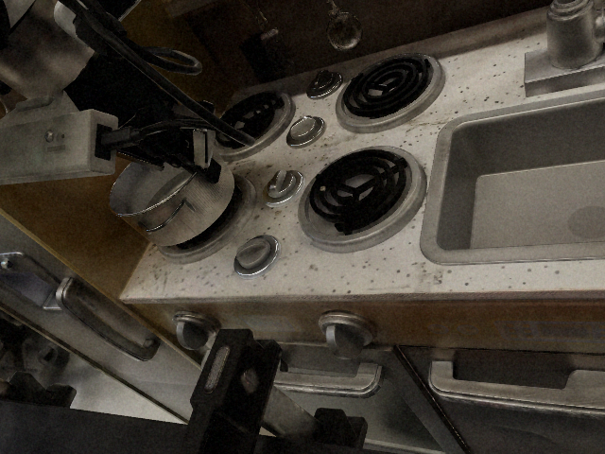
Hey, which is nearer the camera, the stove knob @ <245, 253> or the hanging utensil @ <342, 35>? the stove knob
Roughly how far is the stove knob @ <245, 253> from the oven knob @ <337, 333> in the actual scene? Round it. 5 in
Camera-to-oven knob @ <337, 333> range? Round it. 18 in
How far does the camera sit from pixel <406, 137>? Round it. 21 in
